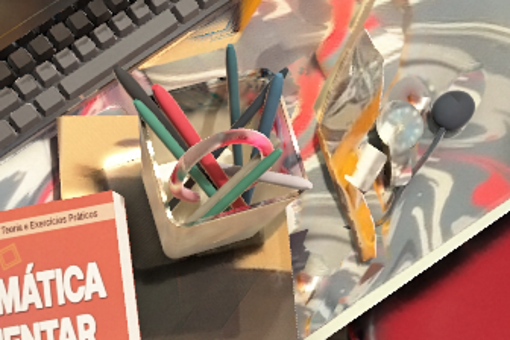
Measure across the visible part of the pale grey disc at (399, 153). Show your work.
Physical size ≈ 7.6 cm
Edge pixels: (399, 100), (399, 186)
Size in the image = 186 − 100 = 86 px
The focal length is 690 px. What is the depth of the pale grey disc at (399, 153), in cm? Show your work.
Distance from the camera = focal length × physical size / size in the image = 690 × 7.6 / 86 = 61.0 cm
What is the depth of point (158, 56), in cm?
60.2
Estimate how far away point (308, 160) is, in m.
0.61
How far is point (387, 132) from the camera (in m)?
0.60
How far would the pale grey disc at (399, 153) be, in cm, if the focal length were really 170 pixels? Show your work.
Distance from the camera = focal length × physical size / size in the image = 170 × 7.6 / 86 = 15.0 cm
